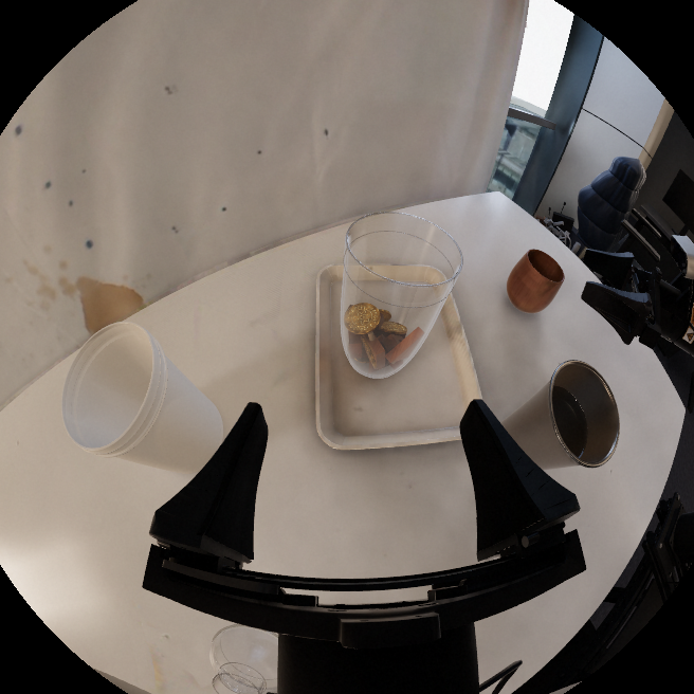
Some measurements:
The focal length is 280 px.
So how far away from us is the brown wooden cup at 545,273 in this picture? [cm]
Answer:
34.1 centimeters.
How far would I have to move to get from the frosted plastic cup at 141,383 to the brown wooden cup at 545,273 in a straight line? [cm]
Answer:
53.8 centimeters.
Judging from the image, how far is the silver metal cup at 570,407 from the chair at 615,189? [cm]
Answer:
134.0 centimeters.
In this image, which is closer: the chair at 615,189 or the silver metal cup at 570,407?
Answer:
The silver metal cup.
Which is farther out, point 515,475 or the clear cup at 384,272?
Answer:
The clear cup at 384,272.
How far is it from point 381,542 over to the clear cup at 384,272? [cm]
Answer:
25.9 centimeters.
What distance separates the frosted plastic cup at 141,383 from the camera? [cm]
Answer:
22.4 centimeters.
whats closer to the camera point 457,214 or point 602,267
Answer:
Point 602,267.
